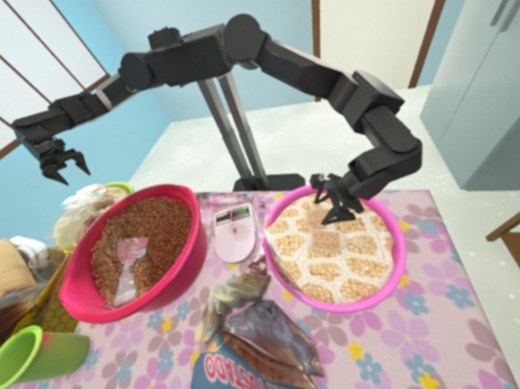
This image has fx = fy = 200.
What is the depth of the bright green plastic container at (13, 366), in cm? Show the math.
Real size ≈ 13.3 cm
Opposite edges: (26, 328), (40, 380)
Size in the image = √((40 - 26)² + (380 - 328)²) = 54 px
Depth = focal length · real size / size in the image = 200 · 13.3 / 54 = 49.3 cm
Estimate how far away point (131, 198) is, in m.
0.731
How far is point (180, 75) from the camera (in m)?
0.682
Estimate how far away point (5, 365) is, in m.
0.500
